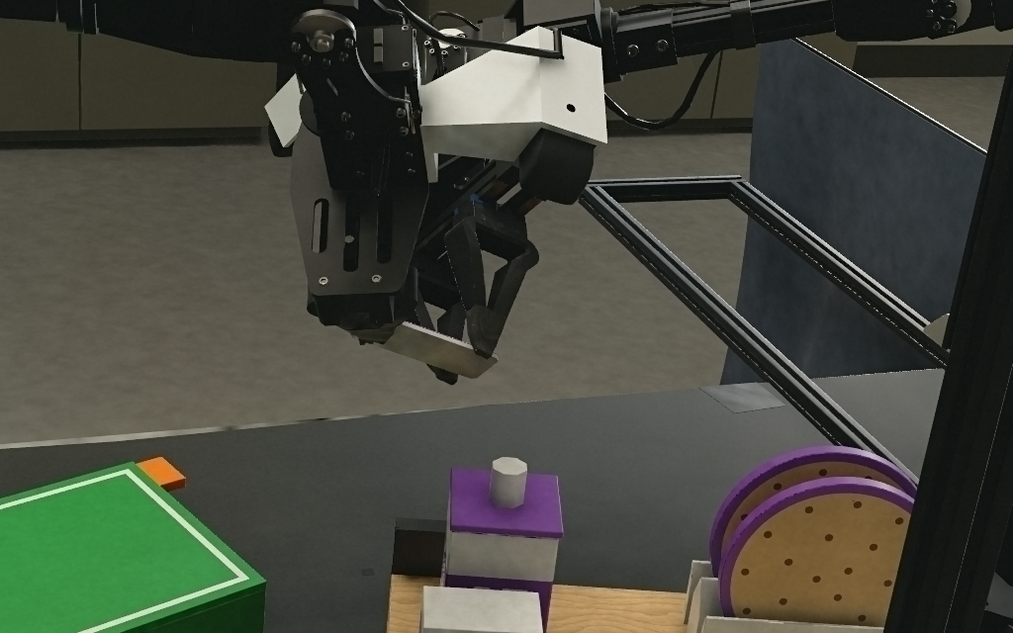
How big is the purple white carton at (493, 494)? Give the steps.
Physical size ~ 5.2 cm
Opposite edges: (450, 492), (559, 499)
Size in the image = sqrt((559 - 450)**2 + (499 - 492)**2) = 109 px
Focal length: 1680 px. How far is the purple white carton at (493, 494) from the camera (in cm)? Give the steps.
Depth = focal length * physical size / size in the image = 1680 * 5.2 / 109 = 80.1 cm
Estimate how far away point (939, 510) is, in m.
0.497
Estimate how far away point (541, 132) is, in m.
0.740
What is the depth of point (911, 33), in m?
0.979
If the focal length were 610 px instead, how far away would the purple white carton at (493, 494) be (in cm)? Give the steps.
Depth = focal length * physical size / size in the image = 610 * 5.2 / 109 = 29.1 cm
